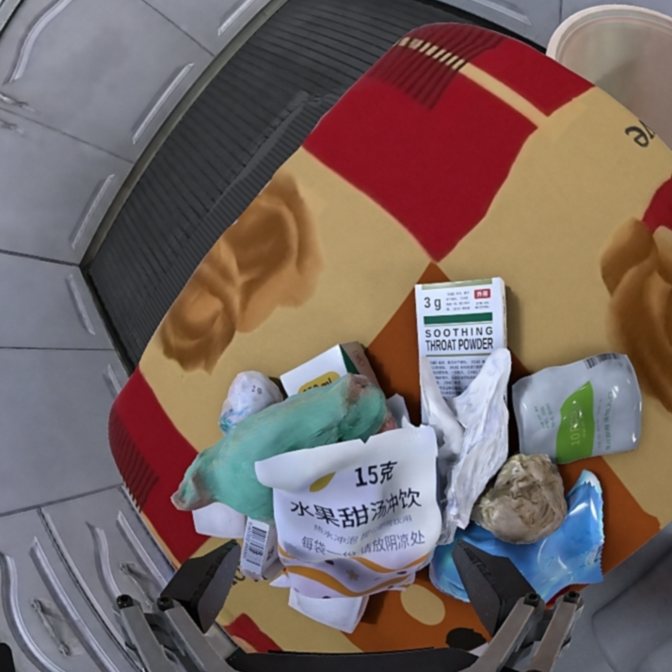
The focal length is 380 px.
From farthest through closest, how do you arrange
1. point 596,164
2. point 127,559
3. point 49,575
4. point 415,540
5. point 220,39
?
point 220,39 → point 127,559 → point 49,575 → point 596,164 → point 415,540

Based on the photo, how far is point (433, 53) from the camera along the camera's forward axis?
0.798 feet

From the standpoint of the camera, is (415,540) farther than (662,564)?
No

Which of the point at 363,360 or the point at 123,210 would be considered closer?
the point at 363,360

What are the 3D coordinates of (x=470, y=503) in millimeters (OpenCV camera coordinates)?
(73, 92, 182)

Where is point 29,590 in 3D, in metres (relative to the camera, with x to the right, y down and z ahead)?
(-0.550, 0.462, 0.401)

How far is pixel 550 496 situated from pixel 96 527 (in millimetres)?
843

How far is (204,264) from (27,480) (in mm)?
690

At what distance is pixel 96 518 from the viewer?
0.637 m

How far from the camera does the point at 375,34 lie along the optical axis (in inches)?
32.23

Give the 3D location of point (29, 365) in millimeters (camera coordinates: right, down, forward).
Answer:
(-818, 86, 767)

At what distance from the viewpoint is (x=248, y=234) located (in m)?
0.308

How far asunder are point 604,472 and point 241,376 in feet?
0.891

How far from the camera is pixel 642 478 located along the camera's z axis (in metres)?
0.179

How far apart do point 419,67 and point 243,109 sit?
950 mm

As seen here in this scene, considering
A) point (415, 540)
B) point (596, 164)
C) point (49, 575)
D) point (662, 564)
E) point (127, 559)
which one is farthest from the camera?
point (127, 559)

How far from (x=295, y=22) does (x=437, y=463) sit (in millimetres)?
1354

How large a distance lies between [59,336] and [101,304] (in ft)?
1.120

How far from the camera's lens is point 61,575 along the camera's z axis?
476 mm

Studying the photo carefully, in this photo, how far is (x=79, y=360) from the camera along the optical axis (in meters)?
0.931

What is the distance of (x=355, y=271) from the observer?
0.268 metres

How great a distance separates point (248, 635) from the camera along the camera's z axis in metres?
0.306

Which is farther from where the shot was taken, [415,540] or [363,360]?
[363,360]
